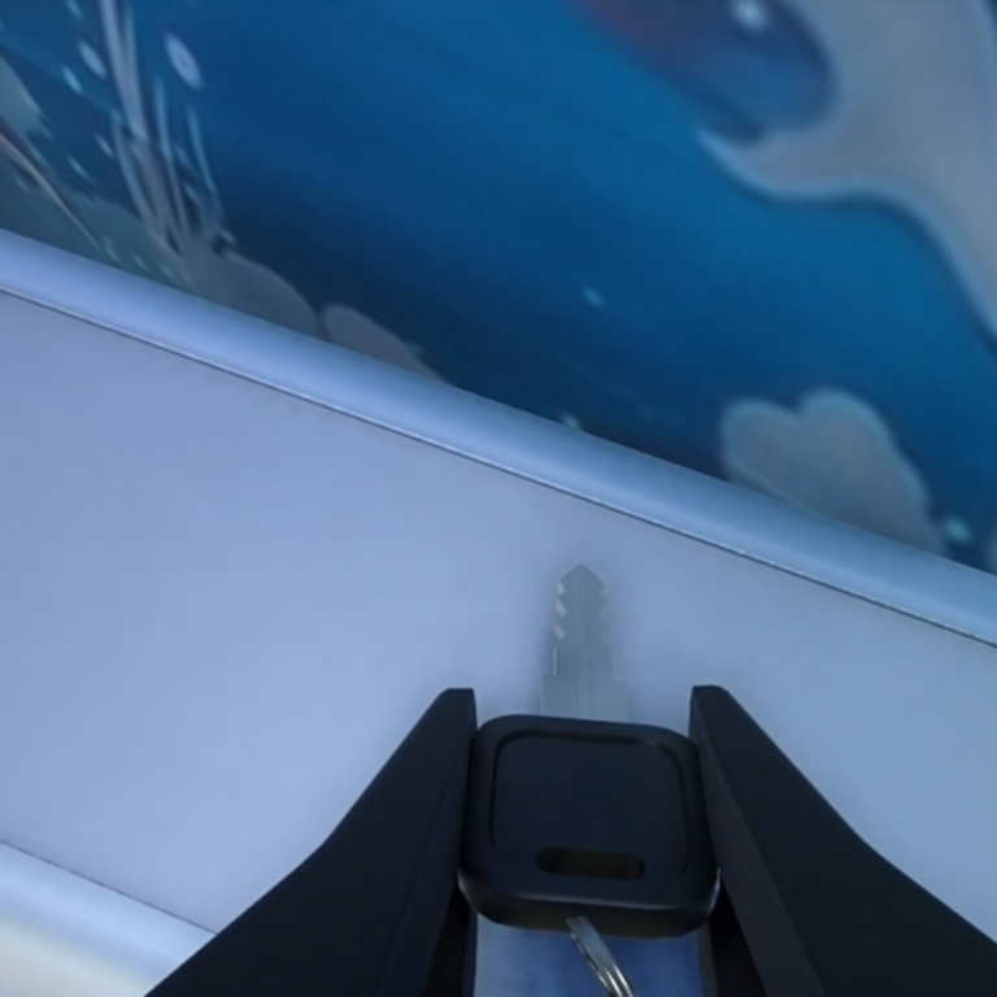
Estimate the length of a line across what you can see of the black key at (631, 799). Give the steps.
Real size ≈ 2.2 cm
Edges: (487, 720), (712, 844)
Apparent size = sqrt((712 - 487)^2 + (844 - 720)^2) = 257 px
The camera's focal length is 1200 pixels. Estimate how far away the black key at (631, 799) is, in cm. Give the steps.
Depth = focal length * real size / apparent size = 1200 * 2.2 / 257 = 10.3 cm
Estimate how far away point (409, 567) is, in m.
0.15
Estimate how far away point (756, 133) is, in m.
0.16
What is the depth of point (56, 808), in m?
0.13
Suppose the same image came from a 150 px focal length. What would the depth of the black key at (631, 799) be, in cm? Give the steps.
Depth = focal length * real size / apparent size = 150 * 2.2 / 257 = 1.3 cm
